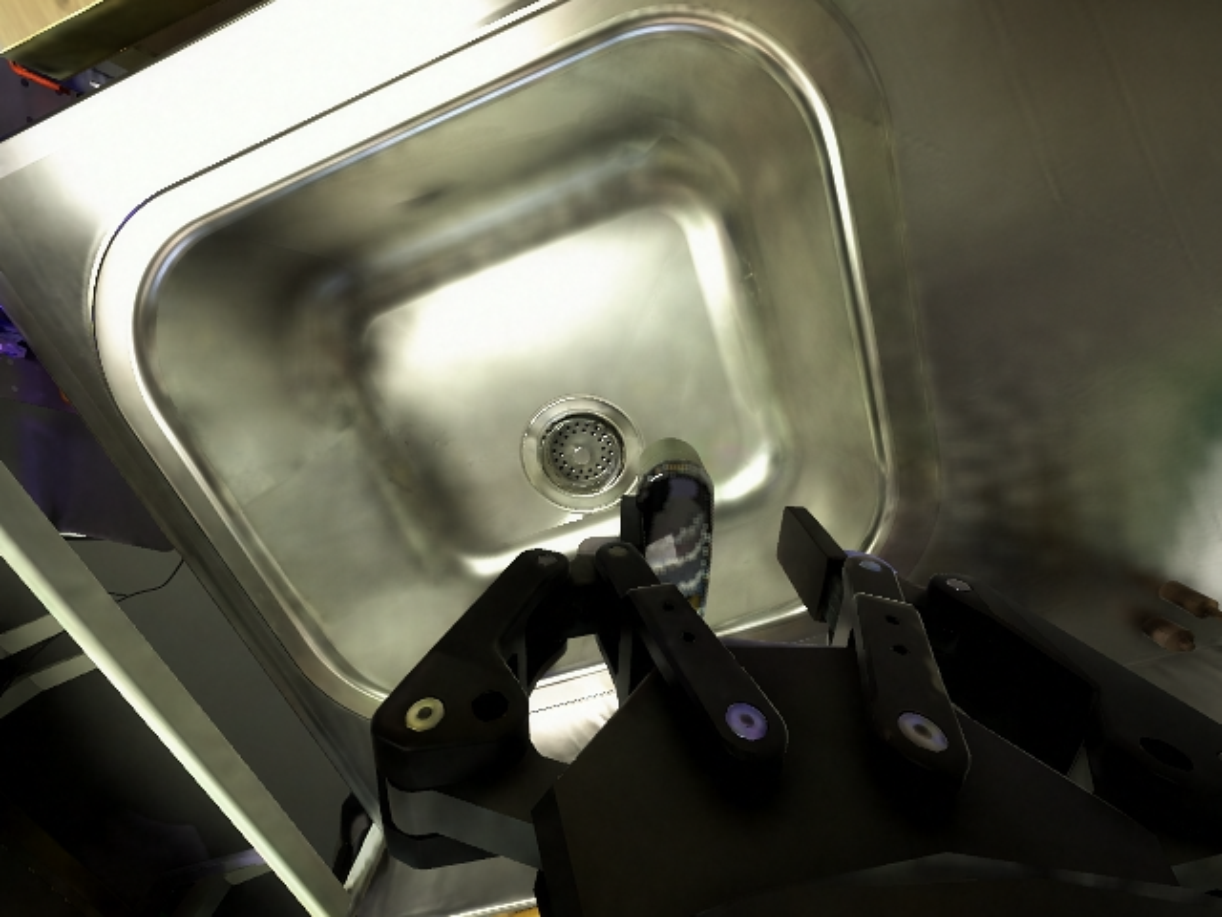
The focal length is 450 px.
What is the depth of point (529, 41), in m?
0.214
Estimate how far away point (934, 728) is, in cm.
6.6
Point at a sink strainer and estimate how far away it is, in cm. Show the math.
Location: (581, 449)
Opposite edges: (540, 455), (621, 455)
Apparent size = 621 - 540 = 81 px
Actual size ≈ 8.1 cm
Depth = focal length × actual size / apparent size = 450 × 8.1 / 81 = 45.0 cm
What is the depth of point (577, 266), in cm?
38.5
